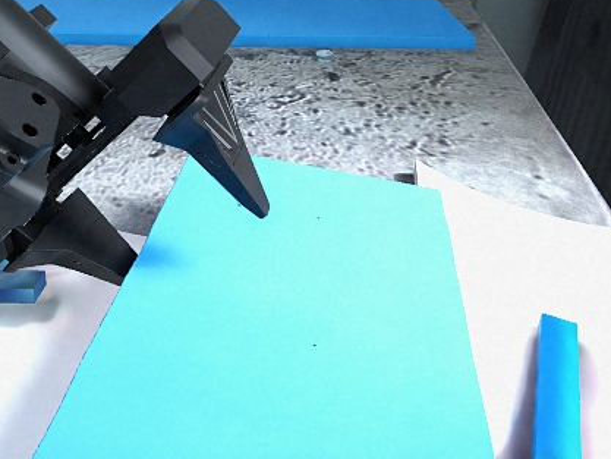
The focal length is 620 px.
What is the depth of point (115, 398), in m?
0.259
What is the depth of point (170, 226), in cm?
36.4
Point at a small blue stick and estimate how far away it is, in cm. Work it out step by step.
Pixel: (556, 335)
Opposite edges: (535, 385), (579, 385)
Size in pixels = 579 - 535 = 44 px
Physical size: about 2.3 cm
Depth = focal length * physical size / size in pixels = 620 * 2.3 / 44 = 32.4 cm
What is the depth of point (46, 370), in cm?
31.9
